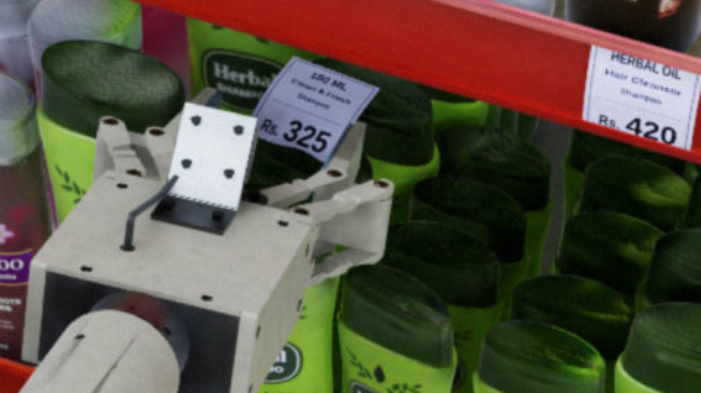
In this photo, does the white price label at pixel [312, 95] lie less than 3000 mm from the point the shot was taken from?
A. No
B. Yes
B
Find the depth of the spot at pixel [455, 59].
A. 1861 mm
B. 3701 mm
C. 936 mm
D. 470 mm
C
Give me the range from the camera to the spot at pixel [390, 37].
A. 1774 mm
B. 940 mm
B
which is nearer, the spot at pixel [136, 367] or the spot at pixel [0, 167]
A. the spot at pixel [136, 367]
B. the spot at pixel [0, 167]
A
The white price label at pixel [312, 95] from the spot at pixel [390, 37], distance?
A. 162 mm
B. 231 mm
C. 114 mm
D. 330 mm
A
what is distance of the spot at pixel [517, 132] to the camera
A. 1307 mm
B. 708 mm
A
